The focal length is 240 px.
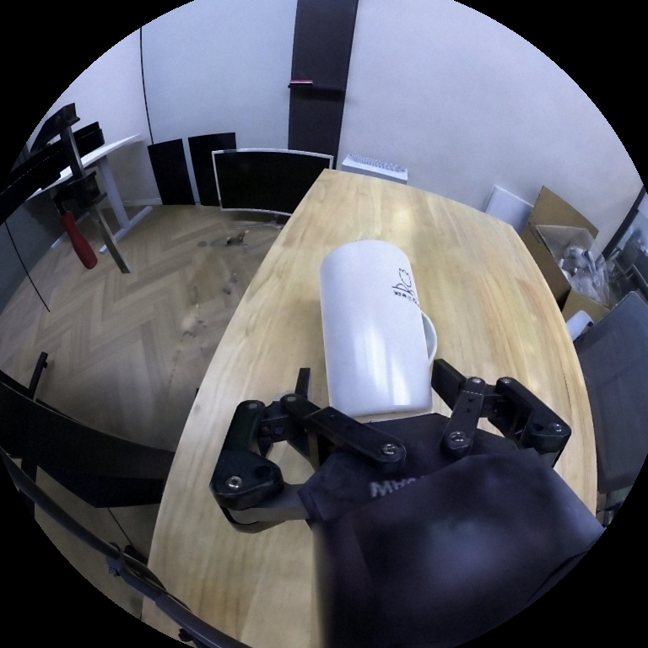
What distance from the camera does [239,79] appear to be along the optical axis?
82.7cm

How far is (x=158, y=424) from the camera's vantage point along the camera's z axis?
2.361 ft

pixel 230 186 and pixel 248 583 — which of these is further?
pixel 230 186

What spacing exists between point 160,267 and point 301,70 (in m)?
1.414

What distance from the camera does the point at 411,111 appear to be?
0.889 metres

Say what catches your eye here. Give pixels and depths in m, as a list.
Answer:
- white mug (361, 295): 0.155 m
- monitor (256, 180): 1.210 m
- packaging (559, 245): 0.802 m

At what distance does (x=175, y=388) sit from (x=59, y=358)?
3.029ft

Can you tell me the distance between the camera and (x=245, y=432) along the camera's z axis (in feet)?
0.281

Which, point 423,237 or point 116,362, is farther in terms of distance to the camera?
point 116,362

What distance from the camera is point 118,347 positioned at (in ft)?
2.866

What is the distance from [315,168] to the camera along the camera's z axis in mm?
1084

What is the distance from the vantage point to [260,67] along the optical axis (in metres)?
0.762

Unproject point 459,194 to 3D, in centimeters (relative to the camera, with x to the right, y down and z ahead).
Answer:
(86.3, -82.6, 120.9)

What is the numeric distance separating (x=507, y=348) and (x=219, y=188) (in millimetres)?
1612

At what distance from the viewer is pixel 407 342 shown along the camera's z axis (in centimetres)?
13.9

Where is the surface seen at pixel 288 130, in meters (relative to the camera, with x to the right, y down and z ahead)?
(-0.210, -1.164, 1.107)

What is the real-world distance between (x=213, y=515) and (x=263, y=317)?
0.182 m

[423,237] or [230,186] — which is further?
[230,186]
